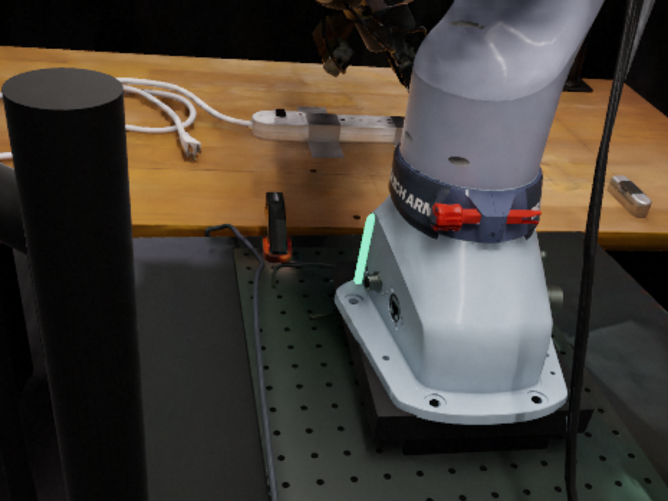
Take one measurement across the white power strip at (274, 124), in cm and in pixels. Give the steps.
Physical size ≈ 8.5 cm
Endpoints: (250, 123), (308, 126)
Size in pixels = √((308 - 250)² + (126 - 123)²) = 58 px
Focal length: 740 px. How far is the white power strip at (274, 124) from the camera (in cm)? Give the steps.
Depth = focal length · physical size / size in pixels = 740 · 8.5 / 58 = 108.4 cm
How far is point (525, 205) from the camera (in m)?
0.552
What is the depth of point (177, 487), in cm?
53.5
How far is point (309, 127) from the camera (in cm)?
107.6
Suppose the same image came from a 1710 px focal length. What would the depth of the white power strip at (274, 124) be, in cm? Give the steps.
Depth = focal length · physical size / size in pixels = 1710 · 8.5 / 58 = 250.6 cm
